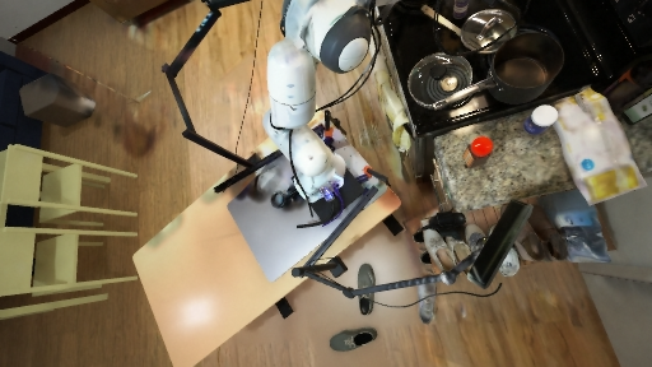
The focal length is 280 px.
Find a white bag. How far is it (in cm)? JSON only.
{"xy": [600, 162], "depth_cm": 80.8}
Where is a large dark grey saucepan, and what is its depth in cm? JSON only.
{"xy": [522, 83], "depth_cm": 90.5}
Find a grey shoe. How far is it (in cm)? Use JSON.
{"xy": [353, 337], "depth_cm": 167.3}
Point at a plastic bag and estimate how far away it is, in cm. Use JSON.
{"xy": [586, 247], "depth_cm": 102.3}
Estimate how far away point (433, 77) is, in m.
0.924
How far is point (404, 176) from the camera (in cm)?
187.0
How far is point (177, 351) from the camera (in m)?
1.218
